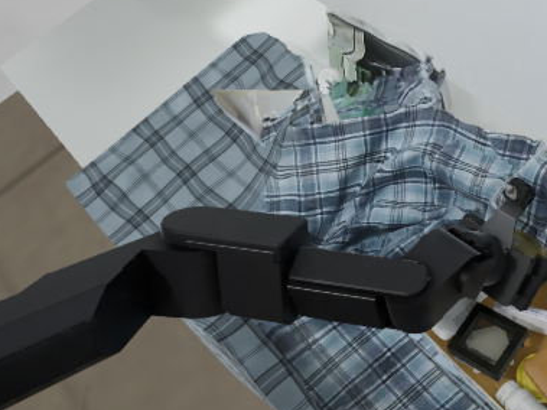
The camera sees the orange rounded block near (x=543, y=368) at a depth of 840 mm.
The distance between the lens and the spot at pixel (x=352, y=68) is 1196 mm.
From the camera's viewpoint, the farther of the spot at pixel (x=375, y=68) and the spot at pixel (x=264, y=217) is the spot at pixel (x=375, y=68).
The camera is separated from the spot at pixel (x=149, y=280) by 855 mm.
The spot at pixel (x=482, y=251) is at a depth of 798 mm.
